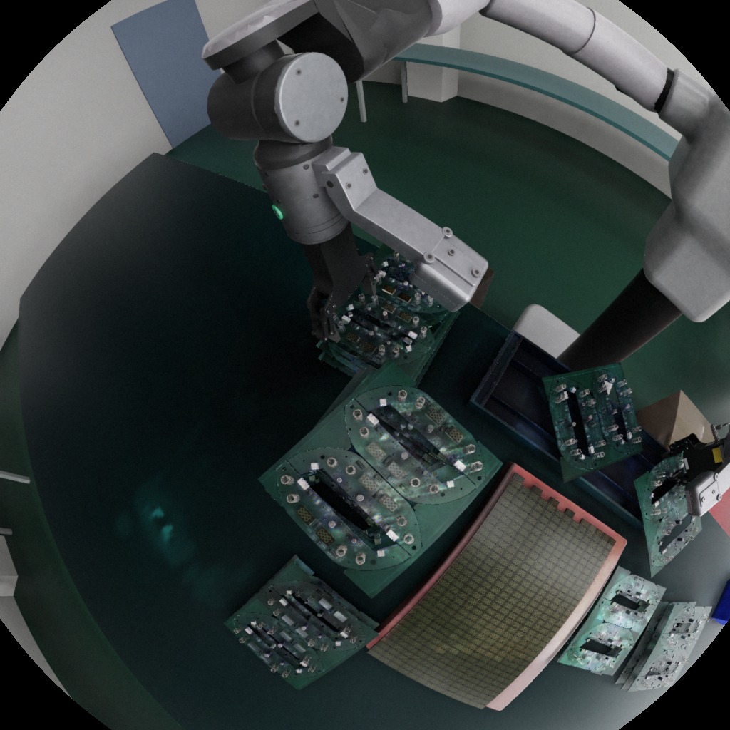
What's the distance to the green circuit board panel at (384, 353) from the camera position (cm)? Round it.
Approximately 43 cm
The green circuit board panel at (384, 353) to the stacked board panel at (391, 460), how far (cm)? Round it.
Approximately 17 cm
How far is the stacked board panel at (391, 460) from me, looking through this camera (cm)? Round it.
Approximately 30 cm
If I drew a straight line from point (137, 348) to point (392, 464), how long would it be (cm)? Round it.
Approximately 67 cm
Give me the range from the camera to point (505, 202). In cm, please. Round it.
Approximately 168 cm
